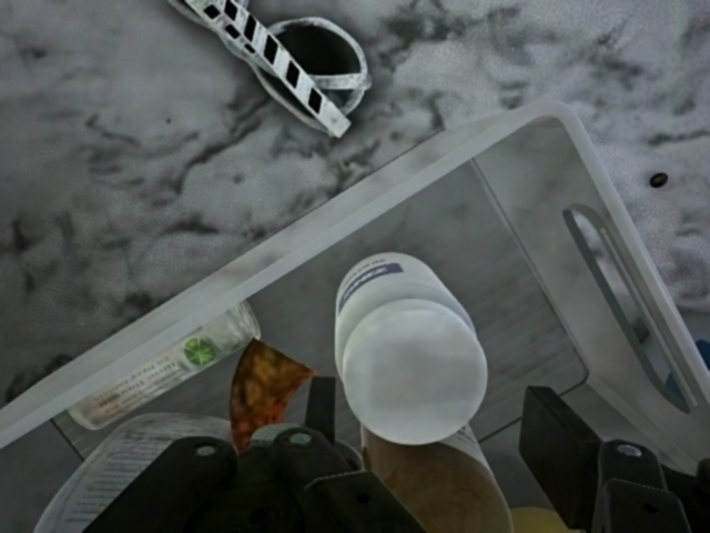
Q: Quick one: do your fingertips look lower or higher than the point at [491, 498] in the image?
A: Higher
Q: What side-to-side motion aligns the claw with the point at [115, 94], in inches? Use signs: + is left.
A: 5
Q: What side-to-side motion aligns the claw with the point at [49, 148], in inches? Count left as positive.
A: 6
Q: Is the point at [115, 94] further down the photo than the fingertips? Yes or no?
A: No
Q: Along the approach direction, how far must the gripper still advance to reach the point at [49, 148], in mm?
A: 115
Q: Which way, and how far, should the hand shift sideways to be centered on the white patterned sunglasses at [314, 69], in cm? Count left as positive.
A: 4
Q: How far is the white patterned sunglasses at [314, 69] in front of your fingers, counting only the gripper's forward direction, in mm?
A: 109
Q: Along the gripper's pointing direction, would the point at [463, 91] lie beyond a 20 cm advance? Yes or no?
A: No
